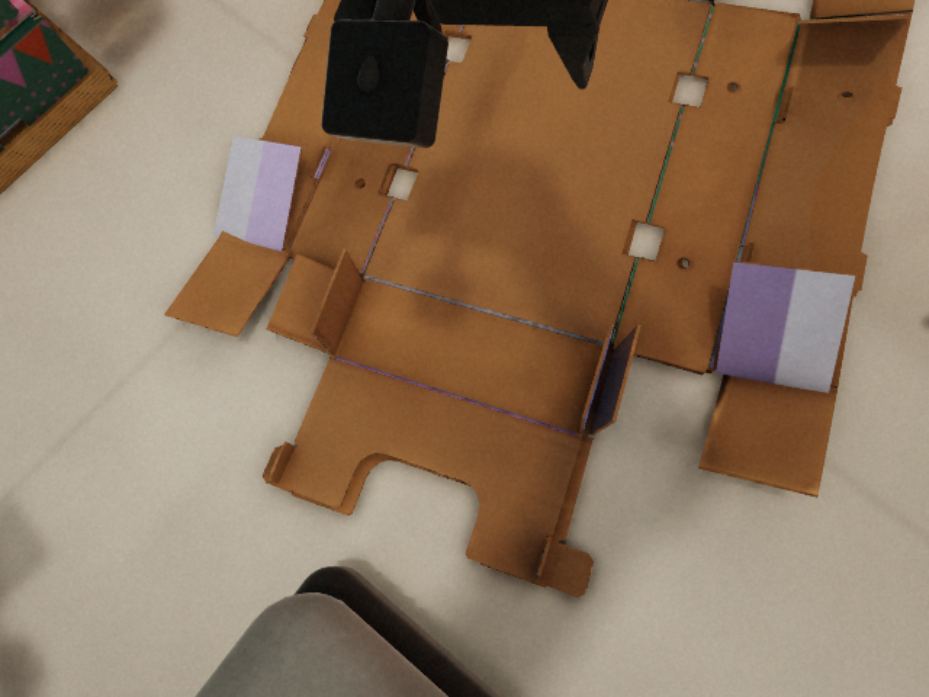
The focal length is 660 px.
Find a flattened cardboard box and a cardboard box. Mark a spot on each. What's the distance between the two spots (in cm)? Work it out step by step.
Flattened cardboard box: at (790, 447), depth ≈ 50.8 cm
Cardboard box: at (463, 336), depth ≈ 62.3 cm
Gap across the image ≈ 25.8 cm
Depth gap = 62.3 - 50.8 = 11.5 cm
Distance = √(gap across the image² + depth gap²) = √(25.8² + 11.5²) = 28.2 cm
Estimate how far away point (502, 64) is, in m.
0.706
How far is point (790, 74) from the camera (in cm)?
65.0
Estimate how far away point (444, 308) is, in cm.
63.3
